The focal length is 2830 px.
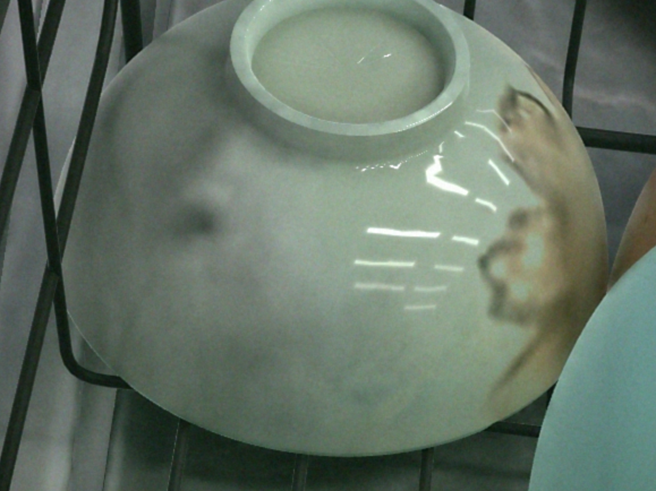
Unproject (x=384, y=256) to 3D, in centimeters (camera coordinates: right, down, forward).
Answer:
(1.2, 0.2, 58.1)

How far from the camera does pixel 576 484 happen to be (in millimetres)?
367

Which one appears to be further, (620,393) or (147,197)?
(147,197)

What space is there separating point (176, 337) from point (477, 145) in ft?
0.247

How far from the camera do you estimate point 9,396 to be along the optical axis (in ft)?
2.136

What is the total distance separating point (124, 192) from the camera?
599 millimetres

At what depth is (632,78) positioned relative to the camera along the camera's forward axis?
2.393 feet

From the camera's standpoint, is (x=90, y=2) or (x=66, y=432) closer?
(x=66, y=432)

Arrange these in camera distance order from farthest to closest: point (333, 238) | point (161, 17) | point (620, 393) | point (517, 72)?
point (161, 17) > point (517, 72) > point (333, 238) > point (620, 393)

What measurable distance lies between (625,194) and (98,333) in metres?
0.157

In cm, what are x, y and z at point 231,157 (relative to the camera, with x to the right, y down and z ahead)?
(-2.0, -1.8, 58.8)

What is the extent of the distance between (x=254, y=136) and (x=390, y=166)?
2.9cm

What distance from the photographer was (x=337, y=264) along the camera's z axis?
0.580 m

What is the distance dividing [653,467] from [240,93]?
25.2 centimetres

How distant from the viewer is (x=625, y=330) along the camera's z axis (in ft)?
1.258

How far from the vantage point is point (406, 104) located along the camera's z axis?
0.596 meters

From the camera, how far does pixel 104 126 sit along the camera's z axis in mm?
615
